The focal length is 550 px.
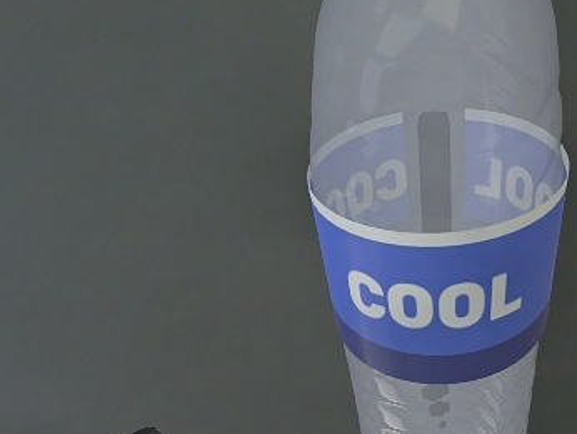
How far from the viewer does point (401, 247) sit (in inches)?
4.40

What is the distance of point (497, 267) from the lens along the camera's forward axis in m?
0.111

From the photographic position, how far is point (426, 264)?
4.40 inches

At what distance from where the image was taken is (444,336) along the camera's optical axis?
0.121 m

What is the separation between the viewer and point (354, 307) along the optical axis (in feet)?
0.434

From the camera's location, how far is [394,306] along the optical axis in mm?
122

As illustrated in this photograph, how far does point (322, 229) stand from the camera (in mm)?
131

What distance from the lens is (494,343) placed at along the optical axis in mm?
123

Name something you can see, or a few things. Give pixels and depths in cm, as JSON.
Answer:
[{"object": "clear bottle", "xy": [449, 34], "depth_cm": 9.6}]

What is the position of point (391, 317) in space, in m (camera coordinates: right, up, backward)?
(0.025, -0.024, -0.124)
